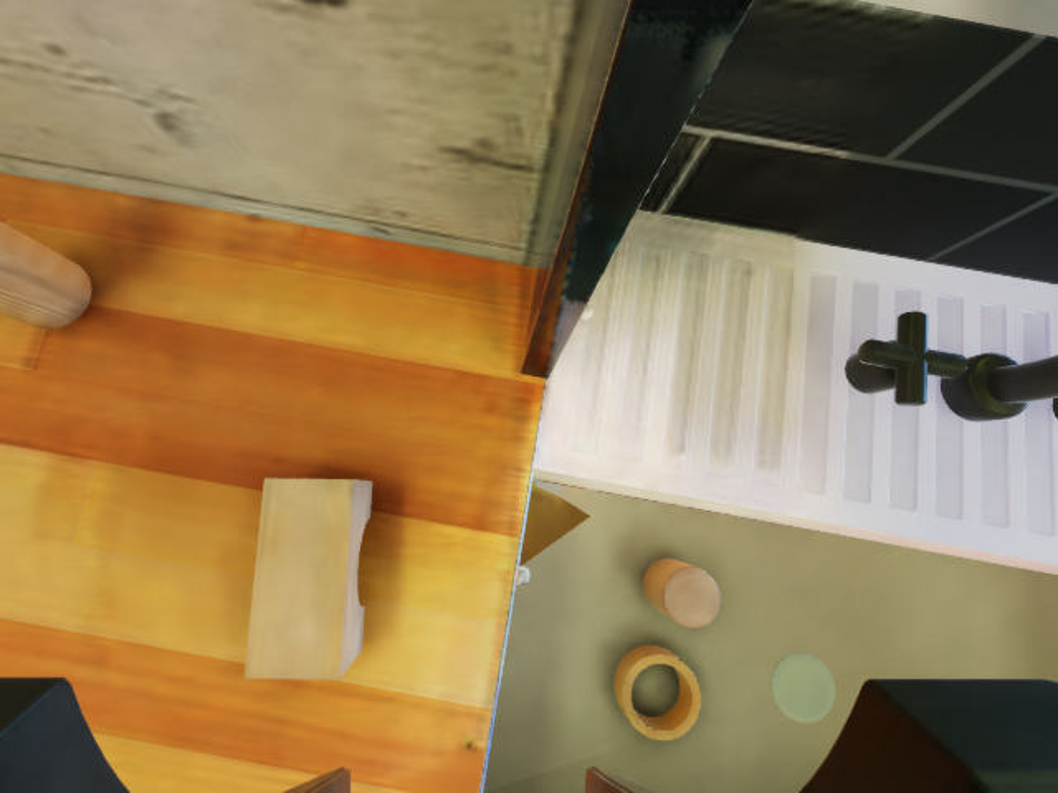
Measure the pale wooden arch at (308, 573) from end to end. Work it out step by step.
Physical size ≈ 5.9 cm
Edges: (302, 678), (314, 479)
Apparent size = √((314 − 302)² + (678 − 479)²) = 199 px
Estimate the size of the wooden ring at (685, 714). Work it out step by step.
Physical size ≈ 3.9 cm
Edges: (629, 720), (685, 664)
Apparent size = √((685 − 629)² + (720 − 664)²) = 79 px
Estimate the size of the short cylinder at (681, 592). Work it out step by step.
Physical size ≈ 4.0 cm
Edges: (645, 574), (718, 611)
Apparent size = √((718 − 645)² + (611 − 574)²) = 82 px
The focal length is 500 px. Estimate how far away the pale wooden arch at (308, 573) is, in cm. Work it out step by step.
Depth = focal length × physical size / apparent size = 500 × 5.9 / 199 = 14.8 cm
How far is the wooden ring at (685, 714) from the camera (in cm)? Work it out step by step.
Depth = focal length × physical size / apparent size = 500 × 3.9 / 79 = 24.7 cm
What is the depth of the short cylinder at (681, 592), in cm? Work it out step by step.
Depth = focal length × physical size / apparent size = 500 × 4.0 / 82 = 24.4 cm
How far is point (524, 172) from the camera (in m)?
0.149
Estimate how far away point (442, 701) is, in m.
0.178
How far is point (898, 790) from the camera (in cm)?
4.2
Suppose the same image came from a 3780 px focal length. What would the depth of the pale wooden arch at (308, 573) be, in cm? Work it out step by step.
Depth = focal length × physical size / apparent size = 3780 × 5.9 / 199 = 112.1 cm
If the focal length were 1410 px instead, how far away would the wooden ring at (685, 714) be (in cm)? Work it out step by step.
Depth = focal length × physical size / apparent size = 1410 × 3.9 / 79 = 69.6 cm
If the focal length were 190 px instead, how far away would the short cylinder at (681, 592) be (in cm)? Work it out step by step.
Depth = focal length × physical size / apparent size = 190 × 4.0 / 82 = 9.3 cm
